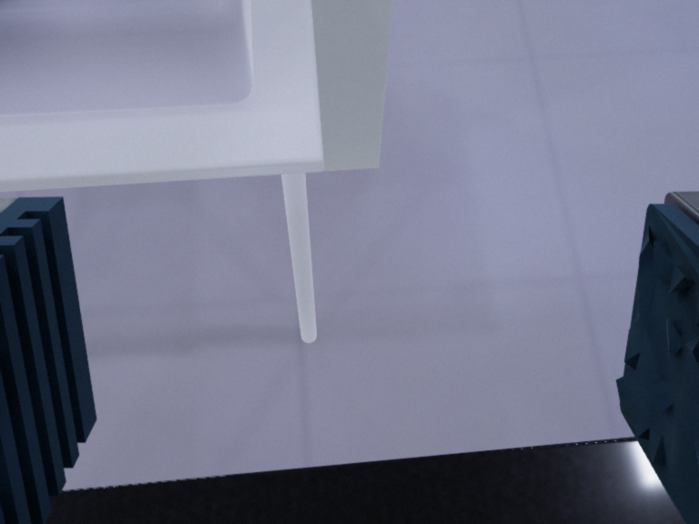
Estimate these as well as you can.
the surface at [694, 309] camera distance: 6.4 centimetres
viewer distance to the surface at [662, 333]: 7.0 centimetres
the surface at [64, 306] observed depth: 7.4 centimetres
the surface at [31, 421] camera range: 6.6 centimetres
